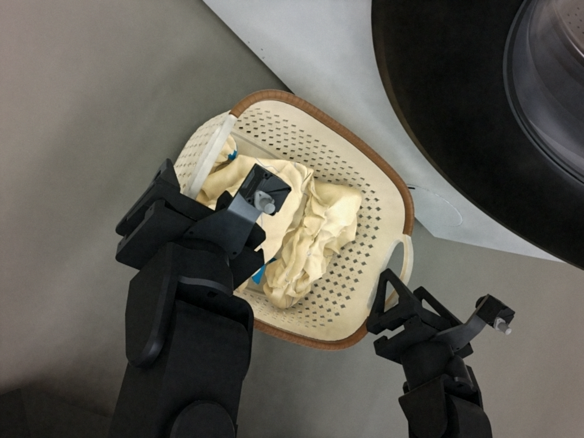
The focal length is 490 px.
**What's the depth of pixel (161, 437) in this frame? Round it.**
27 centimetres

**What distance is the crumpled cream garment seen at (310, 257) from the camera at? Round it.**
60 centimetres

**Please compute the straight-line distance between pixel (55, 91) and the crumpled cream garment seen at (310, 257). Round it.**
34 centimetres

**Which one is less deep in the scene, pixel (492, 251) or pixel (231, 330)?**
pixel (231, 330)

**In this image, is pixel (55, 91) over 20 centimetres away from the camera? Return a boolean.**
true

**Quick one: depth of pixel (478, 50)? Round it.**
36 centimetres

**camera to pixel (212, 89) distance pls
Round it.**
61 centimetres

